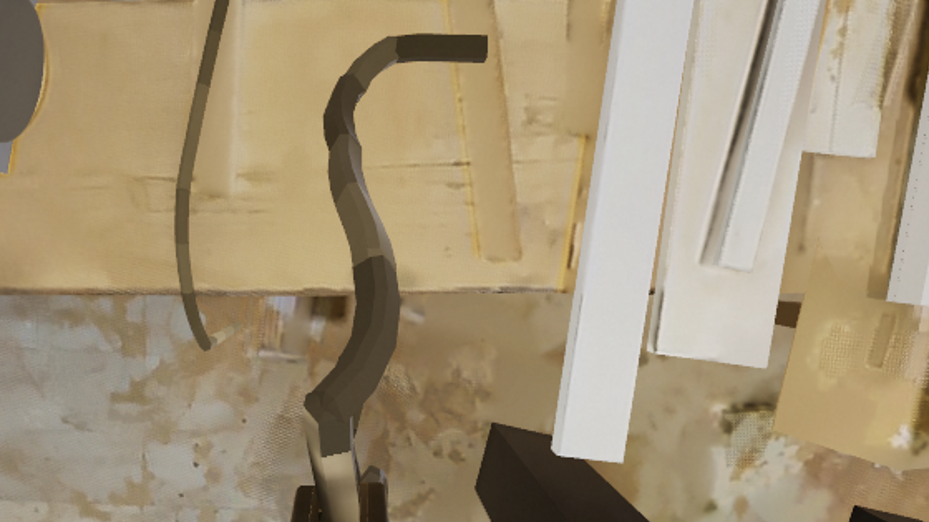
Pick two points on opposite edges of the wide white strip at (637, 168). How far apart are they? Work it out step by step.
Real size ~ 5.2 cm
Edge pixels: (593, 162), (666, 173)
Apparent size = sqrt((666 - 593)**2 + (173 - 162)**2) = 74 px
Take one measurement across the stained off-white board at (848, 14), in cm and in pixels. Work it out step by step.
Real size ~ 5.1 cm
Edge pixels: (824, 11), (893, 21)
Apparent size = sqrt((893 - 824)**2 + (21 - 11)**2) = 70 px
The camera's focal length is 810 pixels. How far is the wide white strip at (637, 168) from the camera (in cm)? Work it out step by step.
Depth = focal length * real size / apparent size = 810 * 5.2 / 74 = 56.9 cm
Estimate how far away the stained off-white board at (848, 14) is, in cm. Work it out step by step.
Depth = focal length * real size / apparent size = 810 * 5.1 / 70 = 59.0 cm
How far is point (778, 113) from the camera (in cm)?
57.9
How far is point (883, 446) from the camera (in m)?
0.639
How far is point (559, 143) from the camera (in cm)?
60.3
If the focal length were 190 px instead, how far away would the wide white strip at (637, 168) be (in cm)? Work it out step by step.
Depth = focal length * real size / apparent size = 190 * 5.2 / 74 = 13.4 cm
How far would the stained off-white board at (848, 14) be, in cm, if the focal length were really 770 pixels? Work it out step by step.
Depth = focal length * real size / apparent size = 770 * 5.1 / 70 = 56.1 cm
